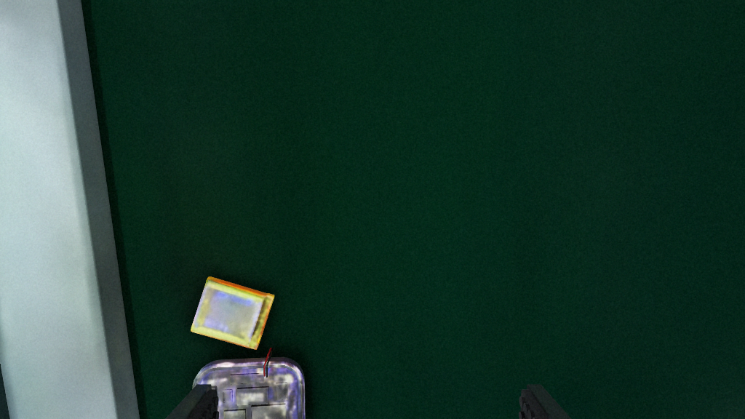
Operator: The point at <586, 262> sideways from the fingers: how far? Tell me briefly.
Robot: 108 mm right, more or less.
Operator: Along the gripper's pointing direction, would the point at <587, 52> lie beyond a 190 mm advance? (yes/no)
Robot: no
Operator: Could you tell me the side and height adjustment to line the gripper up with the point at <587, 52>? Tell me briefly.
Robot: Go 106 mm right and 133 mm up.
